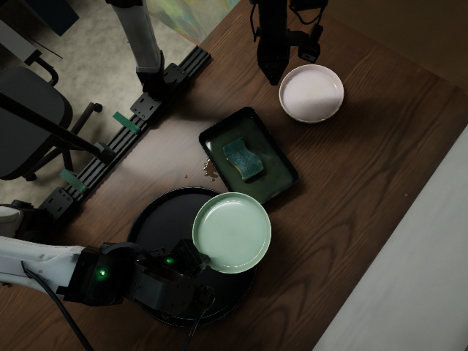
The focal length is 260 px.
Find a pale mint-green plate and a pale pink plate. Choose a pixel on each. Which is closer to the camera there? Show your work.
Pale mint-green plate: pixel (238, 242), depth ≈ 59.8 cm
Pale pink plate: pixel (297, 95), depth ≈ 77.7 cm
Compare the depths: 59.8 < 77.7
Closer to the camera: pale mint-green plate
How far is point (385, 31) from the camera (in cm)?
76.6
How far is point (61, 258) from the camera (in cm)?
34.8
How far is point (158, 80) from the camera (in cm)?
67.4
